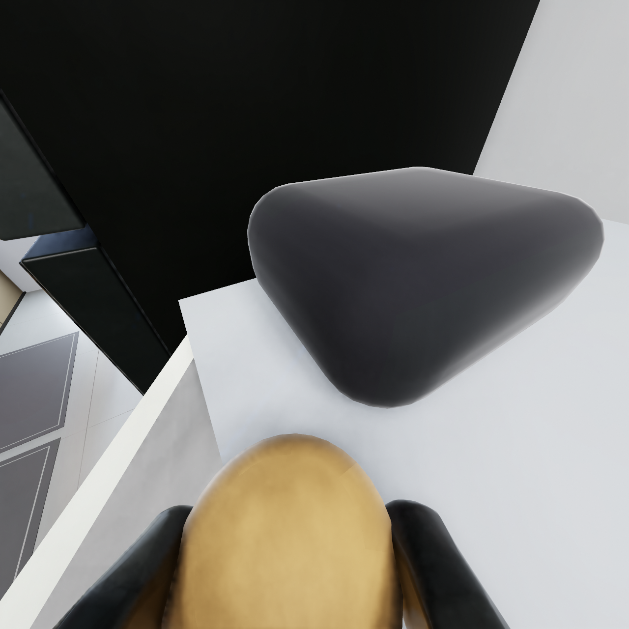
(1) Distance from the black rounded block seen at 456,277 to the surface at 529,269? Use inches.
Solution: 1.7 in
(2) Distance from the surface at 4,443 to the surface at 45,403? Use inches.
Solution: 7.8 in
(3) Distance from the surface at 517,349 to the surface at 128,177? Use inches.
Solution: 13.1 in
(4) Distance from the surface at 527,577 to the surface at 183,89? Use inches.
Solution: 13.5 in
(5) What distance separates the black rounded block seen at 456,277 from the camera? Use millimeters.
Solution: 79 mm
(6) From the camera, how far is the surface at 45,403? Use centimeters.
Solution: 125.0 cm
